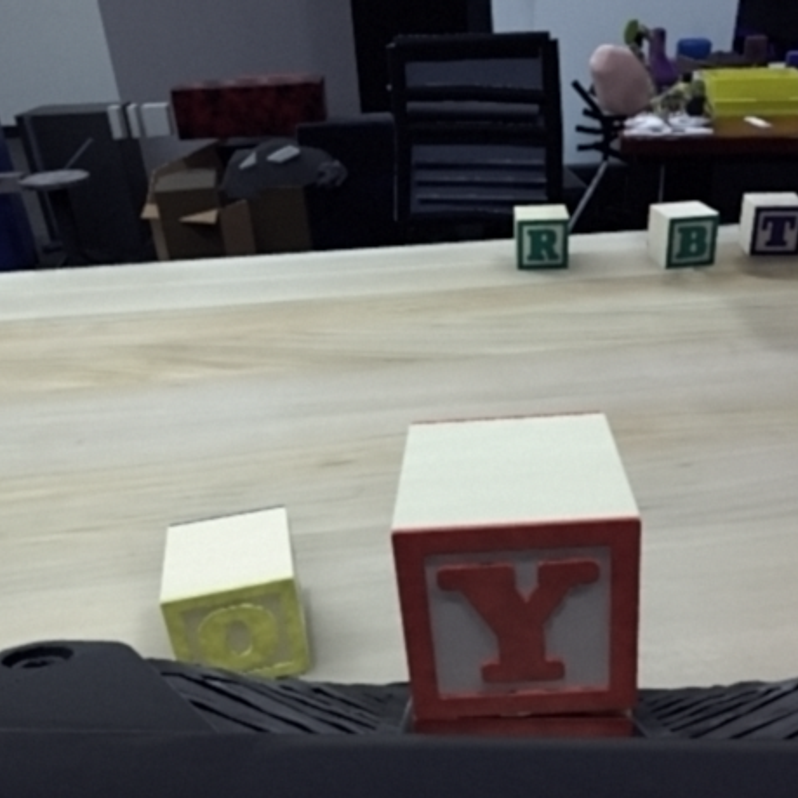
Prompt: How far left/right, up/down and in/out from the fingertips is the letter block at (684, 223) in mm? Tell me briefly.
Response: Estimate: 109 mm right, 128 mm up and 319 mm forward.

